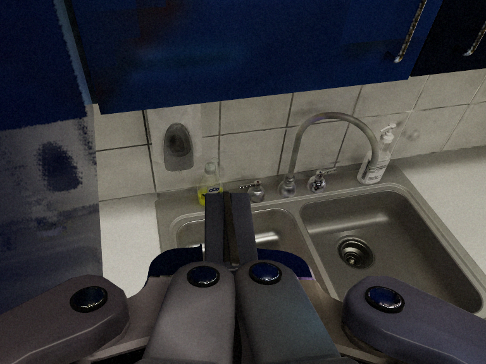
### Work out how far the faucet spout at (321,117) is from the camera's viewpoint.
~36 inches.

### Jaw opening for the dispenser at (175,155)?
~3 inches.

